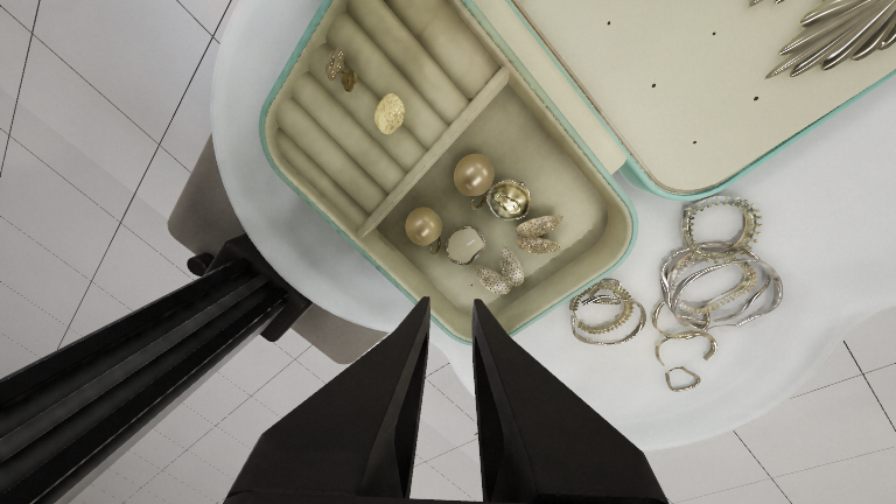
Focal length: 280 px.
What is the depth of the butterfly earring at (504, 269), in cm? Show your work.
Actual span ≈ 2.4 cm
Edges: (484, 285), (518, 260)
Span in the image = √((518 − 484)² + (285 − 260)²) = 42 px
Distance from the camera = focal length × actual span / span in the image = 280 × 2.4 / 42 = 16.0 cm
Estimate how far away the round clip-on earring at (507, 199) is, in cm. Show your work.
Actual span ≈ 2.1 cm
Edges: (486, 199), (530, 199)
Span in the image = 530 − 486 = 44 px
Distance from the camera = focal length × actual span / span in the image = 280 × 2.1 / 44 = 13.4 cm
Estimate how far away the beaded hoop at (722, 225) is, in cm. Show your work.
Actual span ≈ 3.1 cm
Edges: (722, 196), (722, 258)
Span in the image = 258 − 196 = 62 px
Distance from the camera = focal length × actual span / span in the image = 280 × 3.1 / 62 = 14.0 cm
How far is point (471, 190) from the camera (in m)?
0.126
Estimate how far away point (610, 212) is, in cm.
13.3
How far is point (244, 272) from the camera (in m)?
0.422
